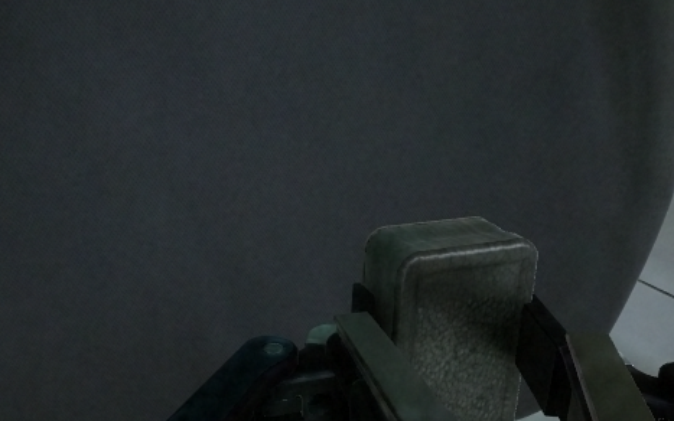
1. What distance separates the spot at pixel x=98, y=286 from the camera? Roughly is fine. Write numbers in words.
eleven inches
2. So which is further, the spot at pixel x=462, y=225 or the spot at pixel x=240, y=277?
the spot at pixel x=240, y=277
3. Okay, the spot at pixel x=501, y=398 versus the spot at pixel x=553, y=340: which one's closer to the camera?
the spot at pixel x=553, y=340
